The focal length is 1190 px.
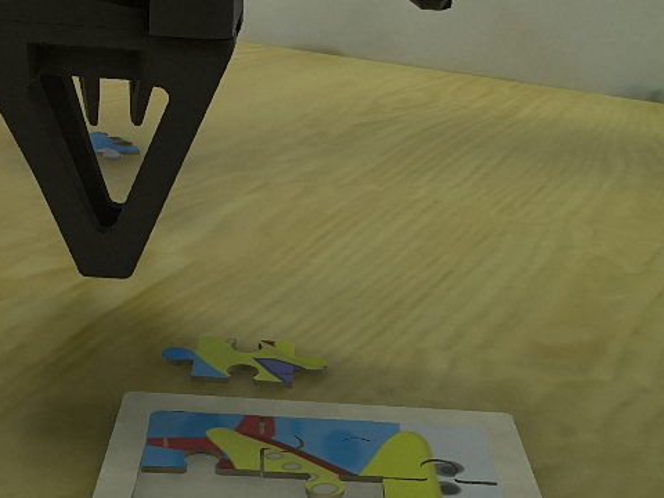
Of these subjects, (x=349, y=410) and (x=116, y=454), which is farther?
(x=349, y=410)

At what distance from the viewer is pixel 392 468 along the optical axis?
0.308 meters

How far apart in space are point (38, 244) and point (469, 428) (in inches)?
8.16

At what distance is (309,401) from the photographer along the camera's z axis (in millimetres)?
341

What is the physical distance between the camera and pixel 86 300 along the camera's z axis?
0.412 metres

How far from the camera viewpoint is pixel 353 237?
1.643 feet

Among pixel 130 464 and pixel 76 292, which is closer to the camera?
pixel 130 464

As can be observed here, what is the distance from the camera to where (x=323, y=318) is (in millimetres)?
413

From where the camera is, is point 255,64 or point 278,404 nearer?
point 278,404

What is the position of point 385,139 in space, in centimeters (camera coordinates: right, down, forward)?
(3.0, -6.2, 67.2)

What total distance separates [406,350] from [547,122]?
15.25 inches

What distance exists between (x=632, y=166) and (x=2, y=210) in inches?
13.43

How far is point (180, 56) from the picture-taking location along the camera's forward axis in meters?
0.297

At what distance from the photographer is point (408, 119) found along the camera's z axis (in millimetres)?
724

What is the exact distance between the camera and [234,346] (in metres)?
0.382

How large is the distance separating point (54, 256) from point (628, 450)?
22.7 cm

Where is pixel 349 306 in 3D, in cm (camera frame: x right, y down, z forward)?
(0.6, 2.0, 42.6)

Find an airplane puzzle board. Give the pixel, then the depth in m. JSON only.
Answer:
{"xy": [502, 447], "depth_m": 0.324}
